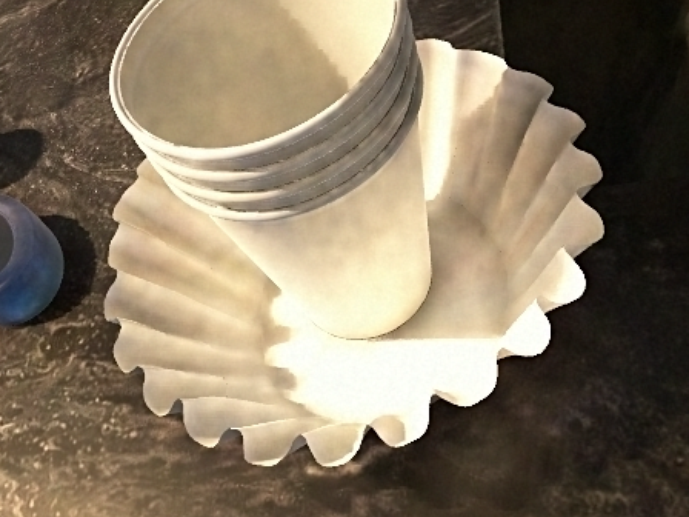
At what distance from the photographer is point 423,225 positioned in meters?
0.264

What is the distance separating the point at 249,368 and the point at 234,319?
0.87 inches

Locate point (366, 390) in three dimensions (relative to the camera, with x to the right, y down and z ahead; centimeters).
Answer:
(0.9, 5.2, 28.5)

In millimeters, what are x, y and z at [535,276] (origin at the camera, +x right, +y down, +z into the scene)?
(70, 7, 269)

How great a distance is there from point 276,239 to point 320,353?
0.092 meters

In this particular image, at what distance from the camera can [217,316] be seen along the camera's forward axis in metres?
0.296

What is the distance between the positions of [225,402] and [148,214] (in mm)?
93

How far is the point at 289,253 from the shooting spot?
227mm

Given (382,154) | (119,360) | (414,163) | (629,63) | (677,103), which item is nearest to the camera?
(382,154)

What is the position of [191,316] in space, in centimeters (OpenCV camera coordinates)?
(-6.1, 2.3, 28.8)

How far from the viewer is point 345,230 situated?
22.0 centimetres

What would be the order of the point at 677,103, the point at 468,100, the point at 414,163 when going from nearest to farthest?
the point at 414,163 → the point at 468,100 → the point at 677,103

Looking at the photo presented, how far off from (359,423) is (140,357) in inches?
3.32

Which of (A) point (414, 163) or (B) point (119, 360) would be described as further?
(B) point (119, 360)

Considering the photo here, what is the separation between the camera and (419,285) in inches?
11.19

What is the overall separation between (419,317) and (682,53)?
16.18 inches

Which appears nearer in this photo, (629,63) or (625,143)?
(629,63)

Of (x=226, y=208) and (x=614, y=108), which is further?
(x=614, y=108)

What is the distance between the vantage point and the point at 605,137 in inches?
28.83

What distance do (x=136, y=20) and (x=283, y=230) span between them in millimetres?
79

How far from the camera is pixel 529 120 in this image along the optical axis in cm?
28.0

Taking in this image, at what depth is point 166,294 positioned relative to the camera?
27.9 centimetres

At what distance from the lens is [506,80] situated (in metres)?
0.277
